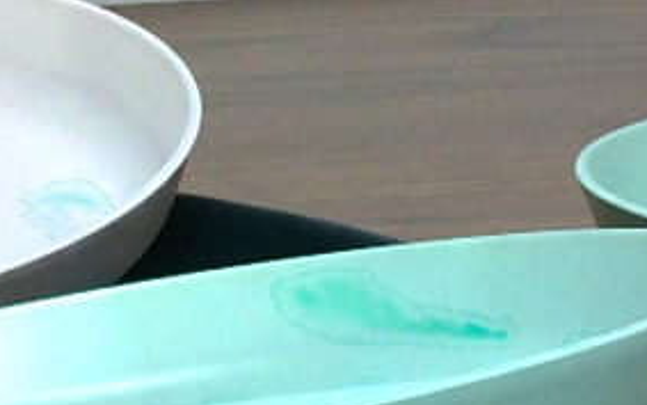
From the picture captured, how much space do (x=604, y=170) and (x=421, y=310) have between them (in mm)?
179

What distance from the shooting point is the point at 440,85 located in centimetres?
117.3

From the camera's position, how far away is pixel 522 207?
40.39 inches

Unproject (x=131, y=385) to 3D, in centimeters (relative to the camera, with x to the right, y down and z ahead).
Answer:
(-3.1, 2.9, 80.1)

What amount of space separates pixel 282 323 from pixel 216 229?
0.10 metres

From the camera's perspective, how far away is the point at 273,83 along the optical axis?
1.18 m

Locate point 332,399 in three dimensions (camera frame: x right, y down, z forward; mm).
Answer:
(1, 30, 772)

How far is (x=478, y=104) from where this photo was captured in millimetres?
1148

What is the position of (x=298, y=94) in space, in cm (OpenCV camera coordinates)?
(-0.6, -2.5, 116.1)

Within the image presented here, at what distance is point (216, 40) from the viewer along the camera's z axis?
1241 millimetres

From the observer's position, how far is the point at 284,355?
0.80m

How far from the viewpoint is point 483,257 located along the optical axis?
78.5 cm

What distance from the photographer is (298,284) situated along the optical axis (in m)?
0.80

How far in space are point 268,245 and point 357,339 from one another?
0.10m

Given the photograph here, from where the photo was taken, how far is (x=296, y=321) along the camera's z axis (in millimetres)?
799
